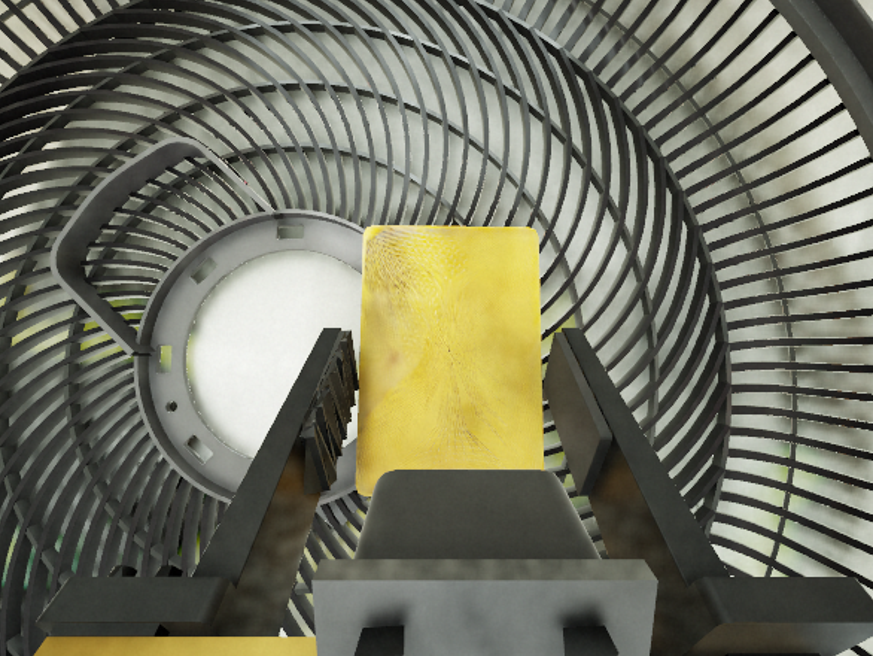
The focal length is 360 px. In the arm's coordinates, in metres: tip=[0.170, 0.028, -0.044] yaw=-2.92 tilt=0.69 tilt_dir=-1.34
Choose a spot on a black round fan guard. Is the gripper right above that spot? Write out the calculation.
Black round fan guard: pixel (858, 38)
Spot straight below the gripper: (450, 359)
Offset right in the image ≈ 0.148 m
Offset up in the image ≈ 0.116 m
Image right, in the arm's axes = (cos(yaw), sin(yaw)) = (cos(-2.92), sin(-2.92)) = (-0.976, -0.220)
Image up, in the arm's axes = (-sin(yaw), cos(yaw)) = (0.220, -0.976)
Move = offset right × image right + offset up × image up = 0.148 × (-0.976, -0.220) + 0.116 × (0.220, -0.976) = (-0.119, -0.146) m
New position = tip + move = (0.170, 0.028) + (-0.119, -0.146) = (0.051, -0.118) m
Length of the move = √((-0.119)² + (-0.146)²) = 0.188 m
Lined up (within 0.02 m)? 0.188 ≥ 0.02, so no
